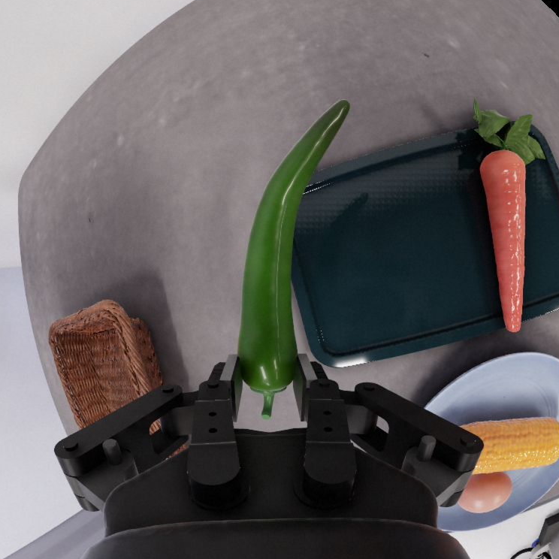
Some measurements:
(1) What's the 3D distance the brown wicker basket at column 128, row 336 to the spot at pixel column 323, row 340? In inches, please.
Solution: Looks like 7.1 in.
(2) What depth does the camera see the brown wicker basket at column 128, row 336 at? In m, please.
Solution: Approximately 0.237 m.
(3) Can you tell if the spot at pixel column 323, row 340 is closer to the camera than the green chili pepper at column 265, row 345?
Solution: No.
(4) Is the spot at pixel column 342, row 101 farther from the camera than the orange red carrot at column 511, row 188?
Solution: No.
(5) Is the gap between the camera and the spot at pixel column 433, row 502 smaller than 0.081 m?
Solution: Yes.
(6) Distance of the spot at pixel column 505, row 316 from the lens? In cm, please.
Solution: It's roughly 16.8 cm from the lens.
